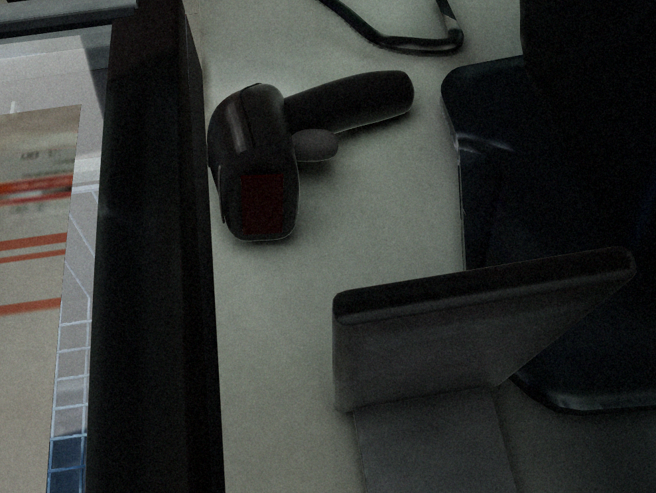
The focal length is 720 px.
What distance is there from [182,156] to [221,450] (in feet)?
0.623

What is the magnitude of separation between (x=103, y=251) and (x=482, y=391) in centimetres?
22.3

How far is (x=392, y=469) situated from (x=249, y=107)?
7.42 inches

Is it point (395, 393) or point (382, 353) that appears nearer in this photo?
point (382, 353)

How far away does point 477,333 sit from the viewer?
22.5 centimetres

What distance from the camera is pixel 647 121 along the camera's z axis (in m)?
0.304

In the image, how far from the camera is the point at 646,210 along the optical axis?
12.58 inches

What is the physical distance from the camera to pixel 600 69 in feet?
1.074

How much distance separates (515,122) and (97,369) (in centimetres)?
26.6

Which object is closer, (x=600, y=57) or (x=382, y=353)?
(x=382, y=353)

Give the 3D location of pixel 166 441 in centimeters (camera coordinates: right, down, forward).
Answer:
(-7.8, 9.4, 34.8)

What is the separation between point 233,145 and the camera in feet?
1.147

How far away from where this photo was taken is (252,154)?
0.346m

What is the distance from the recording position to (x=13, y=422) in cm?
36.7

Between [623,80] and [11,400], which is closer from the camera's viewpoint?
[623,80]

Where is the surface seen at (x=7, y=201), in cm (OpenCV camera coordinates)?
(-19.9, -2.8, 44.7)

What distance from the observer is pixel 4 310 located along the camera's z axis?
1.320 feet
